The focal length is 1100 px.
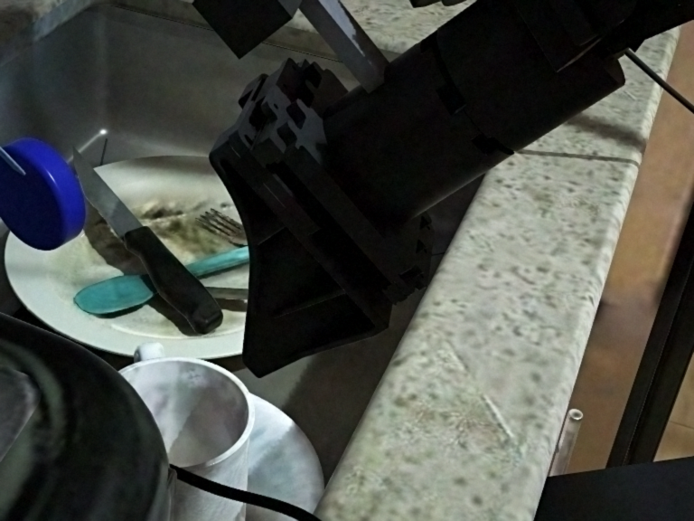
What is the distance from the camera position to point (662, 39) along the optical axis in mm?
956

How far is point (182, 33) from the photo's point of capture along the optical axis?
3.197 ft

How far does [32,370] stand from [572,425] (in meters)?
0.590

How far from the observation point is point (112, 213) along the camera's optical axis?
2.927 feet

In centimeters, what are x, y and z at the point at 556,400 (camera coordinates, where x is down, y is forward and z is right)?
(7.3, 57.3, 10.9)

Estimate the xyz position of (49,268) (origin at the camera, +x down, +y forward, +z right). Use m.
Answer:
(0.006, 0.851, -0.230)

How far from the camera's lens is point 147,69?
3.307ft

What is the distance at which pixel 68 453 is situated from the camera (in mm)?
257

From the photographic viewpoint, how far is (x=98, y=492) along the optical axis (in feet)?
0.817

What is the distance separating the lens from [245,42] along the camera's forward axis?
1.253 ft

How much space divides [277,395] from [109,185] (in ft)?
0.879

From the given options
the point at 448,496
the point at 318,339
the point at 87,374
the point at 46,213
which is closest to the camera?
the point at 87,374

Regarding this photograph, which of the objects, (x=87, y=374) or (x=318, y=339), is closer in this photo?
(x=87, y=374)

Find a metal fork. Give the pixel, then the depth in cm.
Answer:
(239, 233), 93.2 cm

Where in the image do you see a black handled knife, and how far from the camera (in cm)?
(200,308), 82.0 cm

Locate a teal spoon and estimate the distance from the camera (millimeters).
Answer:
(133, 289), 848 millimeters

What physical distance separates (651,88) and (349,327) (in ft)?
1.669

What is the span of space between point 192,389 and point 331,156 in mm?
285

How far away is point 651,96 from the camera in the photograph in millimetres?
867

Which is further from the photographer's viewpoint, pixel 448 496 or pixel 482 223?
pixel 482 223
